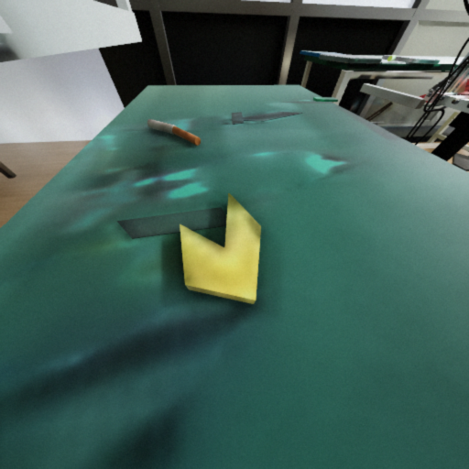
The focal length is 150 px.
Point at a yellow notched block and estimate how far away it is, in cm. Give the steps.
Location: (204, 271)
Edges: (181, 244), (259, 250)
Apparent size = sqrt((259 - 181)^2 + (250 - 244)^2) = 78 px
Real size: about 5.9 cm
Distance = focal length * real size / apparent size = 150 * 5.9 / 78 = 11.3 cm
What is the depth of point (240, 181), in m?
0.19
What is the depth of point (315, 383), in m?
0.08
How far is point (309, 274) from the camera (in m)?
0.12
